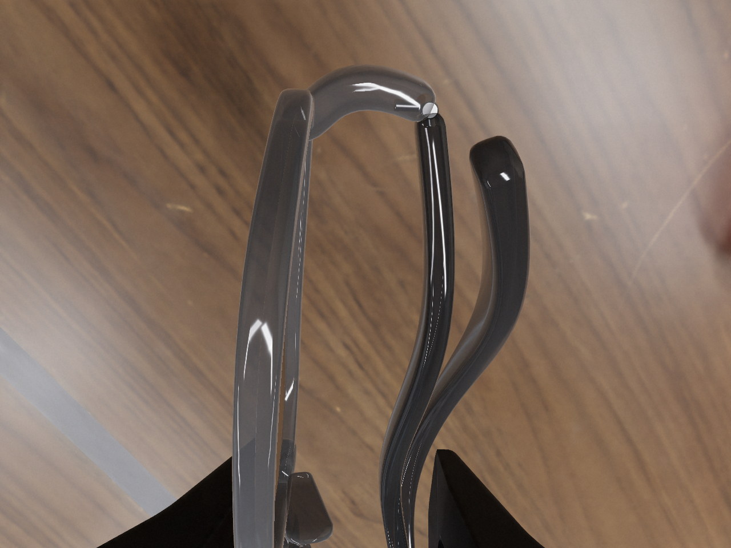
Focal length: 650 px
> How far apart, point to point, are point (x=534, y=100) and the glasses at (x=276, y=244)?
17.5 cm
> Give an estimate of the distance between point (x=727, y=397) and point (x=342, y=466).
16.1 cm
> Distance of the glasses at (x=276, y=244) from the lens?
5.5 cm
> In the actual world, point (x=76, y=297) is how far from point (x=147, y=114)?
8.1 cm
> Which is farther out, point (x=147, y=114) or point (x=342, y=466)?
Point (x=342, y=466)
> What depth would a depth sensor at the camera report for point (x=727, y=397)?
26.0 cm
